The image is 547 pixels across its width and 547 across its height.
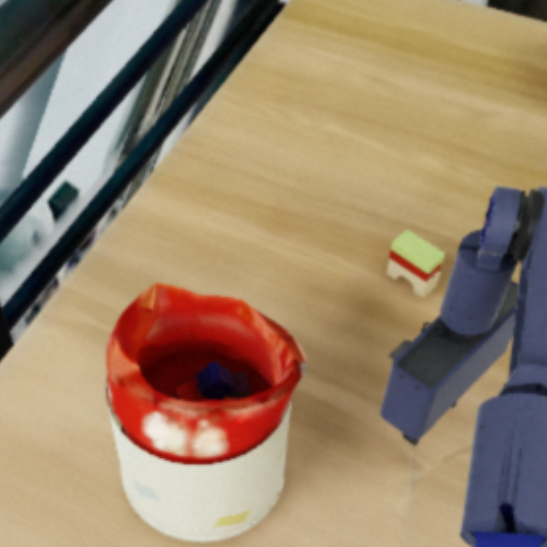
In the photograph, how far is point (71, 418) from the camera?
1076mm

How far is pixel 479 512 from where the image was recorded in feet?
1.863

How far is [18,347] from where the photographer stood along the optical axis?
114.1 centimetres

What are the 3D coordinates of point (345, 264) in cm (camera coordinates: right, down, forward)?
(9.5, -1.0, 124.8)

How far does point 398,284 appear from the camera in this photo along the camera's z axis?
1229 millimetres

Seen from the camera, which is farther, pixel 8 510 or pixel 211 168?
pixel 211 168

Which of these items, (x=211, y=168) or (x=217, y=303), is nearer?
(x=217, y=303)

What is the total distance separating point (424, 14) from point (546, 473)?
3.810ft

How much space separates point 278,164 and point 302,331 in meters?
0.304

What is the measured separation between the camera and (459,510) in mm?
1020

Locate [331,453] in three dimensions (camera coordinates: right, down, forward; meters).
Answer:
(0.069, 0.210, 1.060)

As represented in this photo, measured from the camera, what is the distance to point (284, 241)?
4.173 feet

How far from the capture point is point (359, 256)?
125.7 cm

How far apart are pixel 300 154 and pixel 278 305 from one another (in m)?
0.284

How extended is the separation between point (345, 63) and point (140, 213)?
0.440 metres

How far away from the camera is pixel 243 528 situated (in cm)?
98.5

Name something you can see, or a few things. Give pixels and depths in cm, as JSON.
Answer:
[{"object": "round cream container", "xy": [182, 457], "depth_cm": 85.2}]

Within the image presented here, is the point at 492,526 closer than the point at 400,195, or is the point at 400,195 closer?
the point at 492,526
